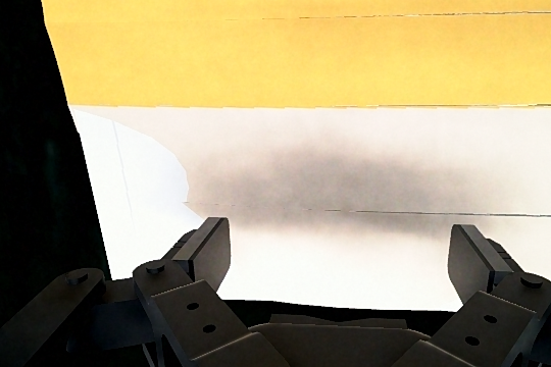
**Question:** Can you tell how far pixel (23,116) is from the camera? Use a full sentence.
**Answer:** The camera sees pixel (23,116) at a depth of 6.7 inches.

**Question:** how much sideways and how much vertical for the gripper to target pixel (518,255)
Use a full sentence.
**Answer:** To center pixel (518,255) on the tool axis, the gripper moves 3.1 inches to the right and 0.6 inches down.

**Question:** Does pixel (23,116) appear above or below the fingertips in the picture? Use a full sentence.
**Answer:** Pixel (23,116) appears above the fingertips in the picture.

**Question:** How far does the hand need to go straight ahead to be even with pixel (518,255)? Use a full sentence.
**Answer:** The gripper's remaining advance to be level with pixel (518,255) is 0.7 inches.

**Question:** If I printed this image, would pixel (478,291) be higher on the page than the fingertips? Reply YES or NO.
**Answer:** NO.

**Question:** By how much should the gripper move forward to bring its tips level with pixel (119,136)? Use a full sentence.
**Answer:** Moving straight along its axis, the tool tip reaches the level of pixel (119,136) after 0.8 inches.

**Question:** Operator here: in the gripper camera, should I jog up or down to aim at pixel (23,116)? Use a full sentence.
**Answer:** In image space, the end effector points at pixel (23,116) after moving up.

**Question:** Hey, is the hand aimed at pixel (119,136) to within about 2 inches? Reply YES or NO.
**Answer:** NO

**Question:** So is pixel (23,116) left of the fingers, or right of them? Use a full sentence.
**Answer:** Measured against the claw, pixel (23,116) lies left.

